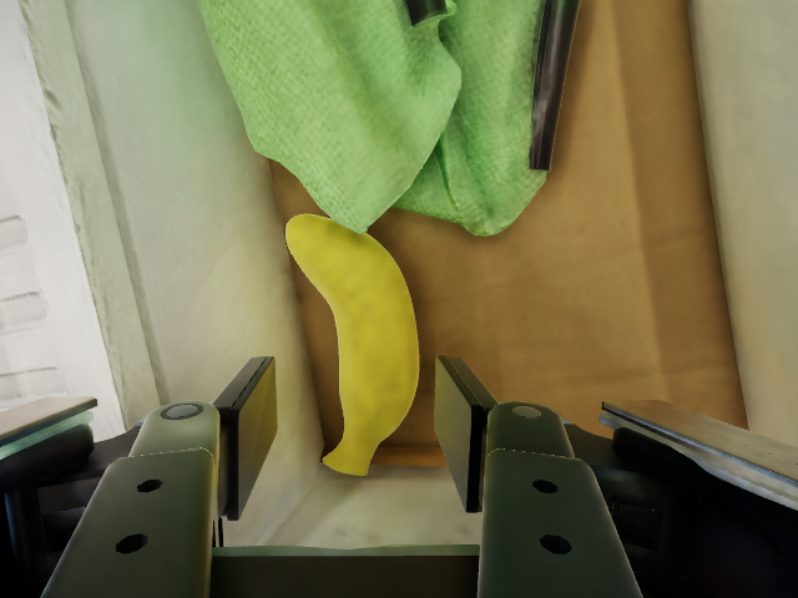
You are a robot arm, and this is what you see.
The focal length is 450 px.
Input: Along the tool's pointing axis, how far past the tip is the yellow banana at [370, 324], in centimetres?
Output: 2.8 centimetres
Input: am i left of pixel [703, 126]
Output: yep
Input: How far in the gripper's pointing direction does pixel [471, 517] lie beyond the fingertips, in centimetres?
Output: 1.0 centimetres
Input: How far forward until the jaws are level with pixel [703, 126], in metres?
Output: 0.019 metres
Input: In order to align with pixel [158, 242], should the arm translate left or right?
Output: left
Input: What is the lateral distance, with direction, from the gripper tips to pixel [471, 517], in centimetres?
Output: right by 3.6 centimetres
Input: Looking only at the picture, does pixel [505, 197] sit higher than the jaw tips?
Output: yep
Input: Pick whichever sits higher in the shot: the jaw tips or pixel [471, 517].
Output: the jaw tips
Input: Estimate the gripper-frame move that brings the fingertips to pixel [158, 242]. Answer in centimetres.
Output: left by 5.5 centimetres, up by 4.1 centimetres, forward by 0.9 centimetres
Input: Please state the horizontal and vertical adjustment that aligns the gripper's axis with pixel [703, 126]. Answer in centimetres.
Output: right by 10.2 centimetres, up by 7.5 centimetres
